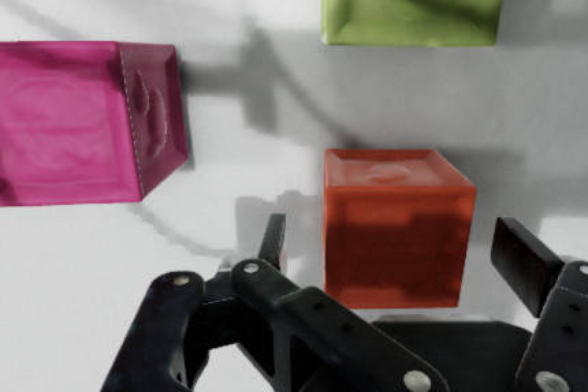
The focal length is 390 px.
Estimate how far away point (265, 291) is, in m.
0.102
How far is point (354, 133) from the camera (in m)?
0.186
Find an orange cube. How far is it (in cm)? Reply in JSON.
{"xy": [402, 253], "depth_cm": 14.7}
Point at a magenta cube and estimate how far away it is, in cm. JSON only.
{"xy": [32, 92], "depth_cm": 12.5}
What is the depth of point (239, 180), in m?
0.192
